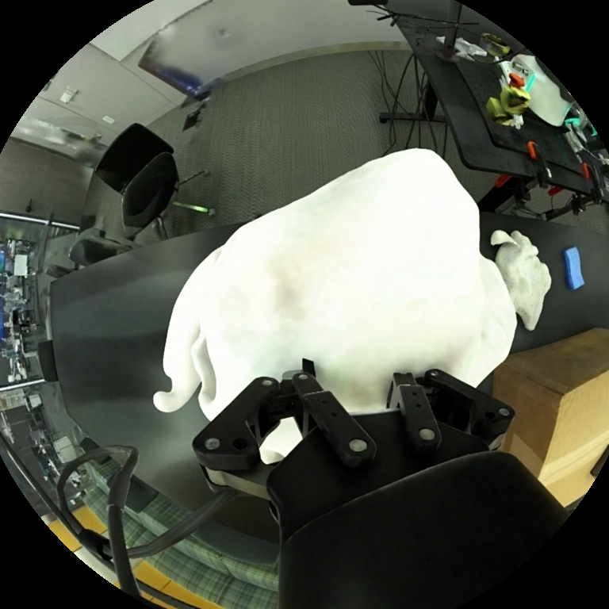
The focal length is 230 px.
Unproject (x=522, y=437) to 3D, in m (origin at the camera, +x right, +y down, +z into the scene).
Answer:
(0.428, 0.260, 0.260)

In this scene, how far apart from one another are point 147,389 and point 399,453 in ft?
3.18

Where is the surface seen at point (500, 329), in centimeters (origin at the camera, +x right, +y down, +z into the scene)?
(18.3, 2.3, 16.4)

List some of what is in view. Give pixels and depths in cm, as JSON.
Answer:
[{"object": "blue sponge", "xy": [568, 273], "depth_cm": 33.9}]

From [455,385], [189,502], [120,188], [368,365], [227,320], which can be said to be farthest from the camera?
[120,188]

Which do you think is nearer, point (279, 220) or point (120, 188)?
point (279, 220)

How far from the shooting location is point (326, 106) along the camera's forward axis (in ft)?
4.06

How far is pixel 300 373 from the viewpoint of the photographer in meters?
0.12

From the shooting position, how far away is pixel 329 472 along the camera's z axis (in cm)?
5.9

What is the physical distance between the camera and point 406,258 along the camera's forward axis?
0.12 meters

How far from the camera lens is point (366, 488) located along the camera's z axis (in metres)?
0.05

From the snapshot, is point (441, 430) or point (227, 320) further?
point (227, 320)

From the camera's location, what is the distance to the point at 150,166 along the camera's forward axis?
1.08 meters

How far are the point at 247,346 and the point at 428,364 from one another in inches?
4.86

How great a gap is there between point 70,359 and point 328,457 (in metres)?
1.91

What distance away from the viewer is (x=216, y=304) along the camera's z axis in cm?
18.8

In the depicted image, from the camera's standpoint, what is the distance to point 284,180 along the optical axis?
1.33m

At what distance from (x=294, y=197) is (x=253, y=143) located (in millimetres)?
607
